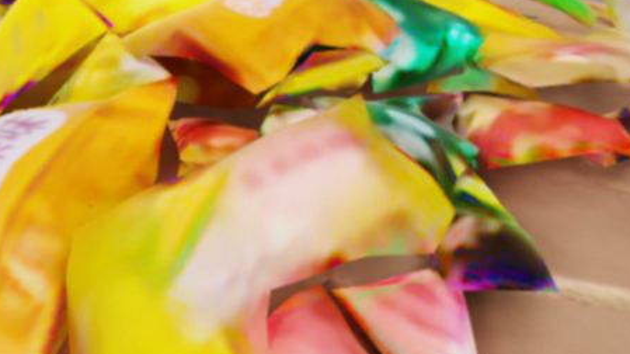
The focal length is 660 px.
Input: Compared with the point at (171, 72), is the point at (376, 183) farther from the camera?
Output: No.
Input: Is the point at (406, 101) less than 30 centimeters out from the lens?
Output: Yes.
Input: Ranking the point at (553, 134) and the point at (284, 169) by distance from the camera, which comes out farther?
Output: The point at (553, 134).
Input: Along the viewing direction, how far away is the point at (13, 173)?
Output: Approximately 11.5 centimeters.
